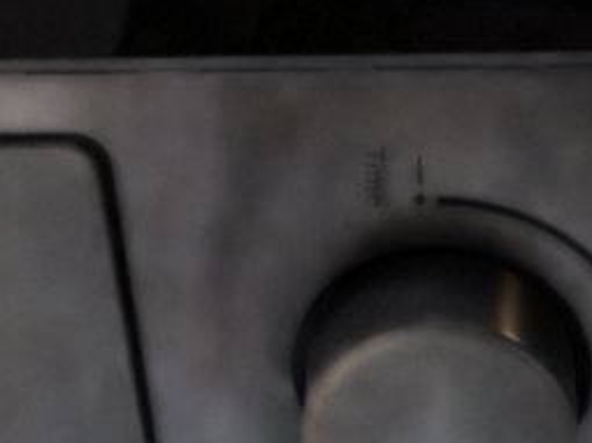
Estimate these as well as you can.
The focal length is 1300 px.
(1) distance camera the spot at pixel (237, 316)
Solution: 5.7 inches
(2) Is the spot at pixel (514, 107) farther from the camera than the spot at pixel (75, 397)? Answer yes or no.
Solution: no
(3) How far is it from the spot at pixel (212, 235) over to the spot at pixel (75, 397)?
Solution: 1.1 inches
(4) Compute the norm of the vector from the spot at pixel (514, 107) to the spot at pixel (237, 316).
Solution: 1.5 inches
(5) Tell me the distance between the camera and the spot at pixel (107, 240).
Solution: 5.5 inches
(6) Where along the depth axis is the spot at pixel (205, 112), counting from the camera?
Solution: 5.2 inches
